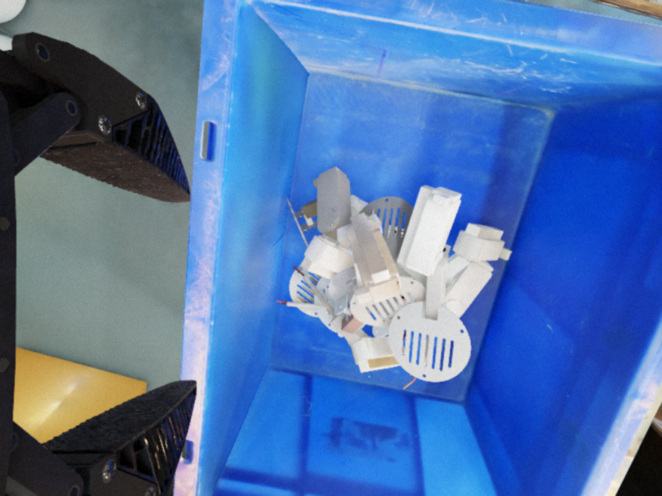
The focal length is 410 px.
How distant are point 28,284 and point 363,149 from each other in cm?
44.7

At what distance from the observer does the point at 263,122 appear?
285 mm

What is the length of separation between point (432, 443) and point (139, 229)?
408 millimetres

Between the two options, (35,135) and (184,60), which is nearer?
(35,135)

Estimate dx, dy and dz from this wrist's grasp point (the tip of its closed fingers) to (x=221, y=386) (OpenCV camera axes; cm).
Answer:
(-1.7, 8.4, 10.7)

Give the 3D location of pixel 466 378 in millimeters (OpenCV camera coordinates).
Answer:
(166, 159, 498)

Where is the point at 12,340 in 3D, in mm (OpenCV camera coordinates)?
(-55, 16, 70)

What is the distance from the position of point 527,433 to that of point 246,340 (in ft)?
0.862

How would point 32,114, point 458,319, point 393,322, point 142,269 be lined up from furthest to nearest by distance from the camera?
point 142,269
point 393,322
point 458,319
point 32,114

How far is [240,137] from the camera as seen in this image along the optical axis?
0.243 m

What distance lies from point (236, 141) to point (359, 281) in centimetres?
17.7

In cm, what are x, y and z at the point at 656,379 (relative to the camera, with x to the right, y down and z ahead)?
(19.9, 8.0, 25.0)

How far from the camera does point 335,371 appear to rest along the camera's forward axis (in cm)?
50.9

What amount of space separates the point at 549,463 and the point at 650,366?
128 mm

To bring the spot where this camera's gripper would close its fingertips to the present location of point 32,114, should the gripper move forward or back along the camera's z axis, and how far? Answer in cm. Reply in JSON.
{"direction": "back", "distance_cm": 10.5}

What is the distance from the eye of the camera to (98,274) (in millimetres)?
501

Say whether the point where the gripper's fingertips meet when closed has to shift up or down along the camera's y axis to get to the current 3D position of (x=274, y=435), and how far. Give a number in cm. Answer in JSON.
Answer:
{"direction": "down", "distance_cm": 16.9}

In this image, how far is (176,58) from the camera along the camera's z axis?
42.3 centimetres

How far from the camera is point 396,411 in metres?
0.473

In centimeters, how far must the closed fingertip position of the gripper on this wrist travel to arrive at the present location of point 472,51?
20.1

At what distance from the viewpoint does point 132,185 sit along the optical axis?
0.161 metres

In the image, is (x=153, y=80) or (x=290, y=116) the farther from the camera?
(x=153, y=80)

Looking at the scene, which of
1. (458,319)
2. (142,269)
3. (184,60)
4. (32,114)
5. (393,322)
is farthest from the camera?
(142,269)

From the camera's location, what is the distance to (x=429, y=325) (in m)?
0.370

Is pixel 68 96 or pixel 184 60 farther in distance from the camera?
pixel 184 60

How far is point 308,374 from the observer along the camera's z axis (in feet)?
1.664

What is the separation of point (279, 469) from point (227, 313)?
183 mm
